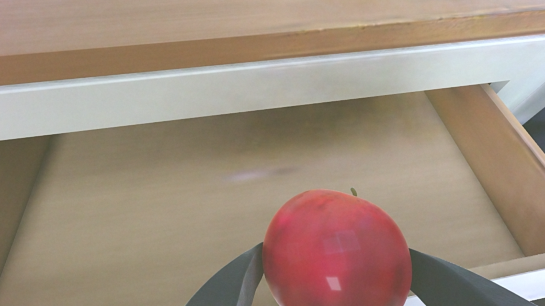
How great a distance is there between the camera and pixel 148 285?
302 mm

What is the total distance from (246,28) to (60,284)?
356mm

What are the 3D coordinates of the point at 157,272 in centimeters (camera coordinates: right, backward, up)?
(-13.7, -30.9, -14.5)

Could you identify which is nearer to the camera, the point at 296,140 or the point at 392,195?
the point at 392,195

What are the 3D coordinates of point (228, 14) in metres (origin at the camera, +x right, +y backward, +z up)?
(-0.040, -0.244, 0.131)

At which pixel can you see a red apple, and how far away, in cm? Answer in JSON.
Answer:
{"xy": [363, 259], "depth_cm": 10.2}

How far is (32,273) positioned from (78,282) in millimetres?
58

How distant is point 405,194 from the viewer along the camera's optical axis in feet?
1.167

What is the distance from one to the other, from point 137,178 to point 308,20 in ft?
1.030

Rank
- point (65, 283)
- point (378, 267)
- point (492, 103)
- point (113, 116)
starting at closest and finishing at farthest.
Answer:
point (378, 267)
point (113, 116)
point (65, 283)
point (492, 103)

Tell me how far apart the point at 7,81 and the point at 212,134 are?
9.02 inches

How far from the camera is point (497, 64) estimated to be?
0.971 feet

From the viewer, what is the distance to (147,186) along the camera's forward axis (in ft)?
1.214

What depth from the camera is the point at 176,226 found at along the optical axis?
33.9 cm

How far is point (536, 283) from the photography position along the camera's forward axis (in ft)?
0.655

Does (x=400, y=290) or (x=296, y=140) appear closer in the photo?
(x=400, y=290)

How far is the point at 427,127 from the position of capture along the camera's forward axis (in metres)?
0.419

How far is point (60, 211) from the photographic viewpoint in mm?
353
